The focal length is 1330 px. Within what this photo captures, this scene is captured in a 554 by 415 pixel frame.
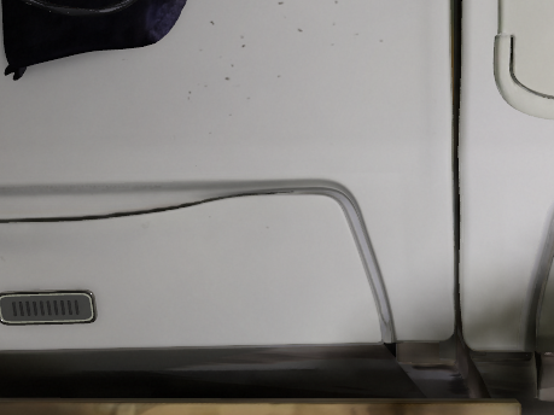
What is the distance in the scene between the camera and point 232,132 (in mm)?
1079

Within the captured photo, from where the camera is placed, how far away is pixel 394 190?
1.058 m

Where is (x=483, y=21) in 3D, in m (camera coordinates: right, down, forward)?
(0.165, -0.149, 1.054)

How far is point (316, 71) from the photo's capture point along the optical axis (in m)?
1.077

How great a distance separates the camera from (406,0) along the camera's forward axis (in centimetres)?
107.7

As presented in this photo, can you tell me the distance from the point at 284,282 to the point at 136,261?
0.124 metres

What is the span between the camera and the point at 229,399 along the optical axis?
44.68 inches

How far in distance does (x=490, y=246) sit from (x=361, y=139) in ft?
0.438

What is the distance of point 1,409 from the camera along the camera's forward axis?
1150mm

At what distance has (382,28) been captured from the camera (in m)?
1.075

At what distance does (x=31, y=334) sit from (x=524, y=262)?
42.0cm

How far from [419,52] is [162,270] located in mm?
277

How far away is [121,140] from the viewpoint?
109.5 centimetres

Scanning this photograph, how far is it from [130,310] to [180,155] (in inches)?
5.58

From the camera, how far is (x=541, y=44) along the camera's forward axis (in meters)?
1.033

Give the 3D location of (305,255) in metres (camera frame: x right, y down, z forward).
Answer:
(0.024, 0.039, 1.083)

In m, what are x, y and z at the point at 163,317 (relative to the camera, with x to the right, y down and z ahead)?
(-0.094, 0.092, 1.121)

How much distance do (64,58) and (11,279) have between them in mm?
190
